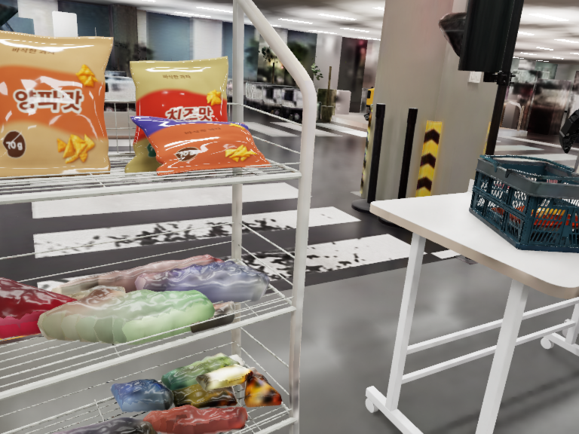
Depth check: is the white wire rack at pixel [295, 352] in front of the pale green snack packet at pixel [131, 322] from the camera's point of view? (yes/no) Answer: no
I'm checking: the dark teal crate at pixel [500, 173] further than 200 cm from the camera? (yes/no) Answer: no
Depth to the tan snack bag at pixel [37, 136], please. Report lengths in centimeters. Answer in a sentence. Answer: It's roughly 69.5 cm from the lens.
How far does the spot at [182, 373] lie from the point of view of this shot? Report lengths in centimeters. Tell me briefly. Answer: Somewhere near 100.8 cm.
